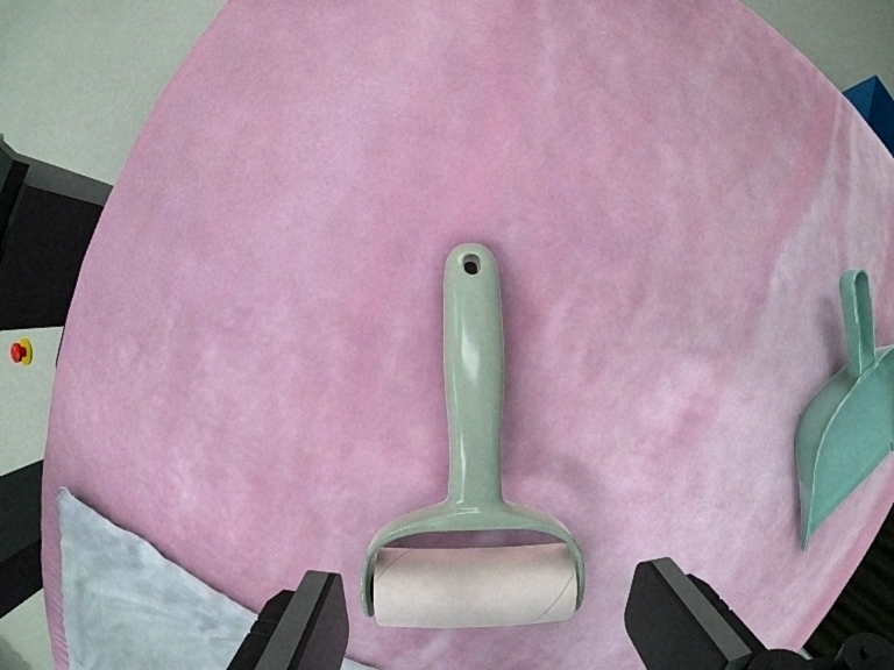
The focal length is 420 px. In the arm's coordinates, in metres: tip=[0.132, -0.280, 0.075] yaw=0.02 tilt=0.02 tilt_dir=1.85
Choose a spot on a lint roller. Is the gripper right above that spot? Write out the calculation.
Lint roller: at (434, 576)
Spot straight below the gripper: (472, 467)
Error right in the picture: about -0.016 m
Error up in the picture: about -0.063 m
Picture right, in the arm's axes = (cos(yaw), sin(yaw)) = (cos(0.02), sin(0.02)) = (1.000, 0.020)
Picture up, in the arm's axes = (-sin(yaw), cos(yaw)) = (-0.020, 1.000)
Move = error right * picture right + error up * picture up = -0.016 * (1.000, 0.020) + (-0.063) * (-0.020, 1.000) = (-0.015, -0.063) m
Goal = tip + move = (0.132, -0.280) + (-0.015, -0.063) = (0.117, -0.343) m
Distance to move = sqrt((-0.015)^2 + (-0.063)^2) = 0.065 m
Lined up (within 0.02 m)? 0.065 >= 0.02, so no
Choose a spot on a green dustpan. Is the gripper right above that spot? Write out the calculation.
Green dustpan: at (856, 421)
Spot straight below the gripper: (472, 467)
Error right in the picture: about 0.304 m
Error up in the picture: about -0.014 m, ignoring height (the point only appears above the landing spot because of the viewpoint)
Picture right, in the arm's axes = (cos(yaw), sin(yaw)) = (cos(0.02), sin(0.02)) = (1.000, 0.020)
Picture up, in the arm's axes = (-sin(yaw), cos(yaw)) = (-0.020, 1.000)
Move = error right * picture right + error up * picture up = 0.304 * (1.000, 0.020) + (-0.014) * (-0.020, 1.000) = (0.304, -0.008) m
Goal = tip + move = (0.132, -0.280) + (0.304, -0.008) = (0.436, -0.288) m
Distance to move = sqrt(0.304^2 + (-0.008)^2) = 0.304 m
Lined up (within 0.02 m)? 0.304 >= 0.02, so no
